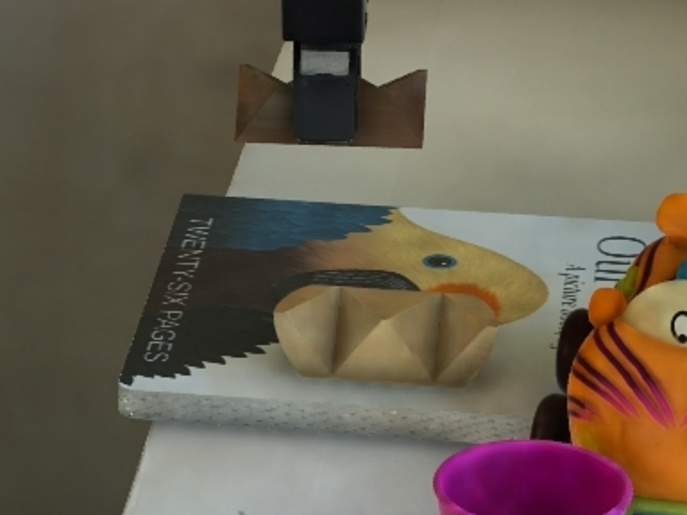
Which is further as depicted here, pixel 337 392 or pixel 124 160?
pixel 124 160

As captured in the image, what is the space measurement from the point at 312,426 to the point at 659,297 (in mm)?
134

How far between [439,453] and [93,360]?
1.888ft

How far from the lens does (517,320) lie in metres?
1.337

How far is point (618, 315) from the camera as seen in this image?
1.226 meters

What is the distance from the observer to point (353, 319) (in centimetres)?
129.1

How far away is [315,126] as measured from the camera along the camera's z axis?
51.21 inches

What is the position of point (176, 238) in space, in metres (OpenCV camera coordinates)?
(-0.060, -0.007, 1.392)

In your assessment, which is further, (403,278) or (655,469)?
(403,278)

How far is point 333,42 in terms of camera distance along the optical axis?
1263mm

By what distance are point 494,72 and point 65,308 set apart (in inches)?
12.36

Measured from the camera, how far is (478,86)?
1574mm

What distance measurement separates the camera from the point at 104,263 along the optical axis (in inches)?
71.08

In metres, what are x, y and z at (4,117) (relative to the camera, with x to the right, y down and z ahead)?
(-0.156, -0.065, 1.783)

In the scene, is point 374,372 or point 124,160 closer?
point 374,372

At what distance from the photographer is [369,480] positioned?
4.102ft

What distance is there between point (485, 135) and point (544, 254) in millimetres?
148

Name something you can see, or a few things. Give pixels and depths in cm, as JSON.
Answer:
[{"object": "light tan notched block", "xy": [398, 342], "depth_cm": 128.3}]
